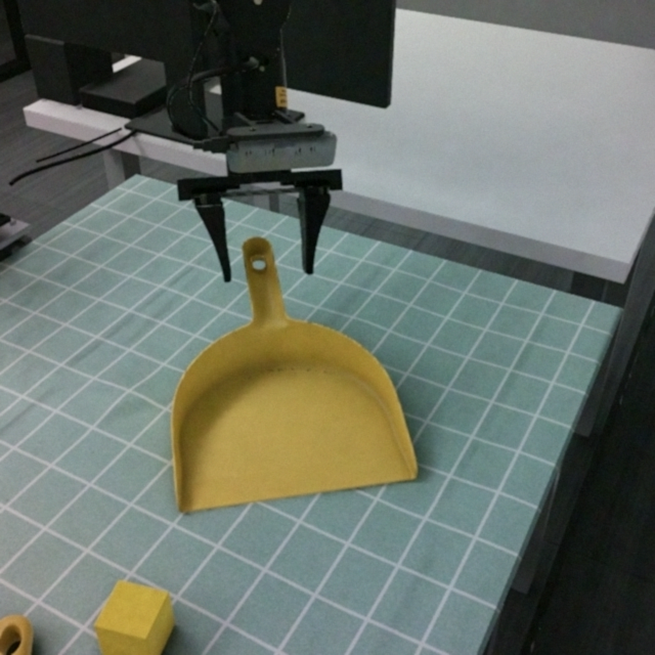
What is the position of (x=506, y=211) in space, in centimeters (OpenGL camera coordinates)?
(20.7, 13.5, -95.7)

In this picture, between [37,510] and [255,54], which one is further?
[255,54]

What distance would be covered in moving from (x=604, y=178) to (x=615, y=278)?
0.628 ft

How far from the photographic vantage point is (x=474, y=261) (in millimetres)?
2243

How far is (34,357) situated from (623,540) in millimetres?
1166

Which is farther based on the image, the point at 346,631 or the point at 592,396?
the point at 592,396

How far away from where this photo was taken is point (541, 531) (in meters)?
1.314

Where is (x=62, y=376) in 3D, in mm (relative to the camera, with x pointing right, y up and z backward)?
(-232, -43, -725)

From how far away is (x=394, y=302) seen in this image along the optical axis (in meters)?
0.814

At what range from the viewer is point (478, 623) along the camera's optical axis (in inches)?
20.97

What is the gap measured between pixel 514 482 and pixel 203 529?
9.25 inches

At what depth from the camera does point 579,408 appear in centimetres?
69.3

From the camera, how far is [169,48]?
1032mm

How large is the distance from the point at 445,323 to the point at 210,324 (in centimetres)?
22.5

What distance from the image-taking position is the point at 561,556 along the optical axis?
1384 mm

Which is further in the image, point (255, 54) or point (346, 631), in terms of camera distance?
point (255, 54)

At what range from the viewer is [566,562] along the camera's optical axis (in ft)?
4.822
